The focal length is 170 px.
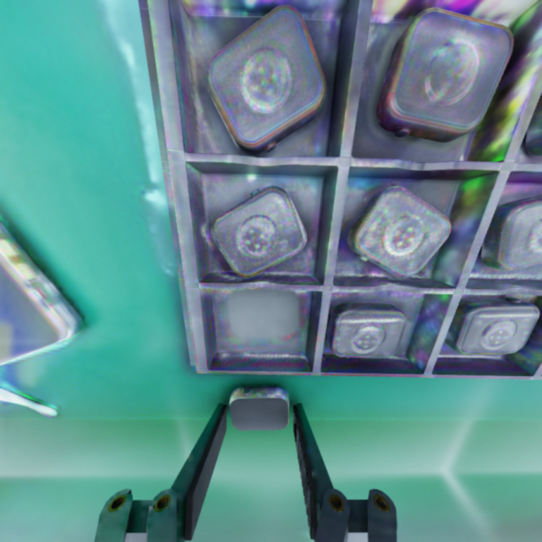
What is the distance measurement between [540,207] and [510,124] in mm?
48

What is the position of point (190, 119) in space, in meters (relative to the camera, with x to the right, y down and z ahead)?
(-0.038, -0.072, 0.080)

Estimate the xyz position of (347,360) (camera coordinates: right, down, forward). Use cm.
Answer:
(5.6, 6.6, 12.4)

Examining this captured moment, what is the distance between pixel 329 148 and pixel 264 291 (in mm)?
89

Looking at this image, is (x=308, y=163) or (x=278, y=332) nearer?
(x=308, y=163)

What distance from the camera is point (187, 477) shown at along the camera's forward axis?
0.285ft

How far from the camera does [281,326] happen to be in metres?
0.122

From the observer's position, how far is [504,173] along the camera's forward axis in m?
0.080

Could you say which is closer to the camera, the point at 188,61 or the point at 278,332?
the point at 188,61

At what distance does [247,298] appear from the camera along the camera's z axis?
0.116 meters

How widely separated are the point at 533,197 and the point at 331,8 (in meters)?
0.139

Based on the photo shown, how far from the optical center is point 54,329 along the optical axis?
113 mm

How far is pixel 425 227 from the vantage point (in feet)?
0.300

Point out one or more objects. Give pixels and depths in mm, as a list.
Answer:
- watch (466, 332): 112 mm

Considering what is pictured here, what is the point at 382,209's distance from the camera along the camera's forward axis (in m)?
0.089

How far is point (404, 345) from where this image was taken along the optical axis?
0.419ft

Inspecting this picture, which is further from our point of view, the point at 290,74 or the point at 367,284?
the point at 367,284

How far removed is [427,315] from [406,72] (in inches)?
5.14
